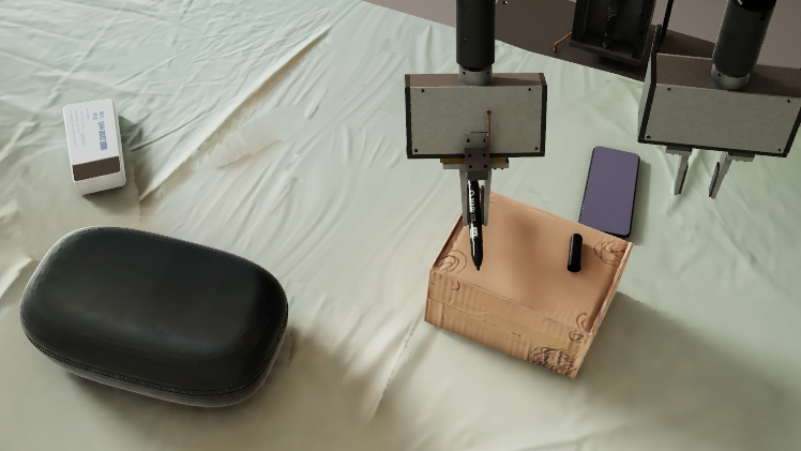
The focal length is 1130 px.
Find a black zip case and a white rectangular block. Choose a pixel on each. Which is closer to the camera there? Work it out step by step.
Black zip case: pixel (193, 327), depth ~ 124.3 cm
White rectangular block: pixel (97, 125), depth ~ 149.6 cm
Comparison: 124.3 < 149.6
Closer: black zip case
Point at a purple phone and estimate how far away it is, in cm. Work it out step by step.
Position in the image: (607, 189)
Edges: (584, 186), (634, 197)
Apparent size = sqrt((634 - 584)**2 + (197 - 186)**2) = 51 px
True size ~ 6.8 cm
Depth = focal length * true size / apparent size = 1130 * 6.8 / 51 = 150.7 cm
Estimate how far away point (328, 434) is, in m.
1.294
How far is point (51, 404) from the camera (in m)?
1.292
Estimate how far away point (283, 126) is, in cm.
155.3
